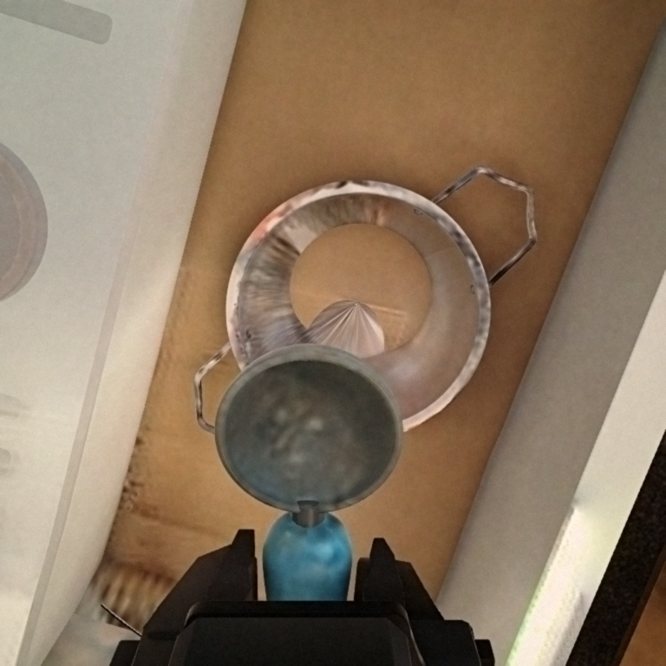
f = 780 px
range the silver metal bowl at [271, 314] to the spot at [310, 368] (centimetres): 16
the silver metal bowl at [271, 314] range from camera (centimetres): 31
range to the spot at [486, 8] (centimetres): 28
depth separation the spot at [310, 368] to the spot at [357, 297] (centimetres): 16
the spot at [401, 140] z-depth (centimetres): 30
